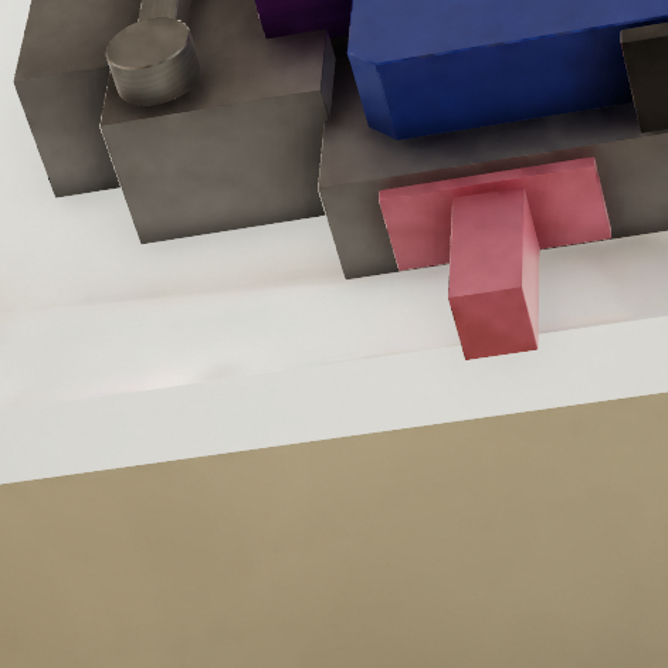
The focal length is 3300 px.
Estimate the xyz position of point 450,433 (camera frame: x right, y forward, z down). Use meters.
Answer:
(0.048, 1.355, 0.041)

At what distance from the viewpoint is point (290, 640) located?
1.44 metres

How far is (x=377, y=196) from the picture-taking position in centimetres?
54.6

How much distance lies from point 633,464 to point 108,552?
22.8cm

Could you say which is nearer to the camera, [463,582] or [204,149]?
[204,149]

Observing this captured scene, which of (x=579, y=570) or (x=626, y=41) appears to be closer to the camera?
(x=626, y=41)

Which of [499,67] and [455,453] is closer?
[499,67]

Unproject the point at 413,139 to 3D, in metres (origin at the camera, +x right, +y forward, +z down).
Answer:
(0.013, 0.550, -0.032)

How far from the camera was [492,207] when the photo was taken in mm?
537

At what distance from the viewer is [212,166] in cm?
56.8

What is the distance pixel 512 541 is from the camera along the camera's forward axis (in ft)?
4.57

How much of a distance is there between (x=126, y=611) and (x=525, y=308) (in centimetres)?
92.6

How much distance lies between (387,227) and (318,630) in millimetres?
898

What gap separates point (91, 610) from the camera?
1.43 metres

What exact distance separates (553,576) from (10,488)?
9.18 inches

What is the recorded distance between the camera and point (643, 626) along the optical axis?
141.9cm

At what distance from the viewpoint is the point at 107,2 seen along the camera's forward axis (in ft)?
1.95
